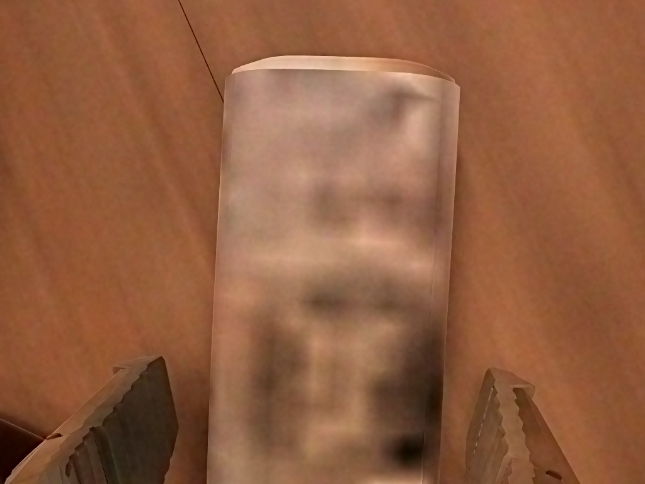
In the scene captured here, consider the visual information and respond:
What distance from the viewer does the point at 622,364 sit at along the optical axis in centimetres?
23.6

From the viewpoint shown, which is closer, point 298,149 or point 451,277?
point 298,149

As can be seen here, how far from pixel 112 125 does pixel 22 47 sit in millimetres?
42

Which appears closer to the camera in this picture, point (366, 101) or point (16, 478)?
point (16, 478)

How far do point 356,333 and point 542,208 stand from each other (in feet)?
0.29

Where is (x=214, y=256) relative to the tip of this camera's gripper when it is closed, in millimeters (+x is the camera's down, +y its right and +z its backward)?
(-35, -35, -36)

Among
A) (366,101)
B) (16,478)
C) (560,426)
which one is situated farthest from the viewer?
(560,426)

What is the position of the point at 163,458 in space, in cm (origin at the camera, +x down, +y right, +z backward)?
(5.8, -4.3, -20.0)

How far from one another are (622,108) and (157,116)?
151 mm

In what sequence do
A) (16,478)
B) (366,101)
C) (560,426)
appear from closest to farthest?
(16,478)
(366,101)
(560,426)

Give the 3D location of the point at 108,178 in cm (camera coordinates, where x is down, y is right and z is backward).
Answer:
(-2.2, -7.2, -25.3)

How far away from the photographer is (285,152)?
0.18m

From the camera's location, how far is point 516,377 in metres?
0.20

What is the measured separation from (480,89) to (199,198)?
9.9 centimetres

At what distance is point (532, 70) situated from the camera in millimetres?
238

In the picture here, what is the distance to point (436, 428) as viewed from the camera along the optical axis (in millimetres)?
189

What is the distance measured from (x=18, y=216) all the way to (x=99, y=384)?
2.51 inches

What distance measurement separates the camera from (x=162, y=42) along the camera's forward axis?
251 mm

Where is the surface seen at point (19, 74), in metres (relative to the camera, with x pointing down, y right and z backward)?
(-0.057, -0.104, -0.256)

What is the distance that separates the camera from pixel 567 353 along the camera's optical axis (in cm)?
23.7

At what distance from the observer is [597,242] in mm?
236

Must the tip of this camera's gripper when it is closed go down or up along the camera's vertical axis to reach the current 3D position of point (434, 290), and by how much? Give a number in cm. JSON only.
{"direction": "up", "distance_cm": 2.8}

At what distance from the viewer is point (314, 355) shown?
0.599 feet

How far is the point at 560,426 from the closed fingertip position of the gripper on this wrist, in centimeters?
8.3

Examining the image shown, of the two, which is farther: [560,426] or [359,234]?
[560,426]

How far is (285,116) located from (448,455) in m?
0.13

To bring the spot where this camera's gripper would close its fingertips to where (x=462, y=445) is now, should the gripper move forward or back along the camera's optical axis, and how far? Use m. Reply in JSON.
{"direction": "forward", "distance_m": 0.027}
